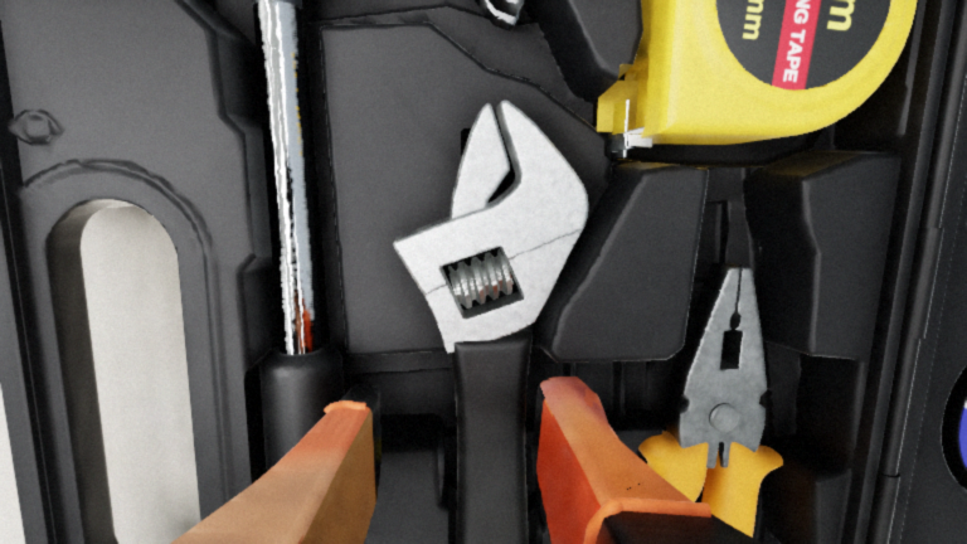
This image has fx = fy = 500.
1. Need depth of the adjustable wrench located at (491, 294) from the camera.
around 0.119 metres
2. Determine the axial distance between the fingertips and point (136, 40).
around 0.014 metres
3. How far are the tips of the gripper jaws from point (428, 382)?
around 0.024 metres
4. Relative to the gripper, how far over to the left or right is point (763, 255)?
0.083 metres right
5. Give the depth of point (763, 255) relative to the camera.
around 0.135 metres
6. You're looking through the wrist camera. How would you move to aim straight at the adjustable wrench located at (491, 294)?
0.008 metres right, then 0.026 metres up
7. How far is point (136, 40) laterally from where the fingertips are?
0.063 metres left
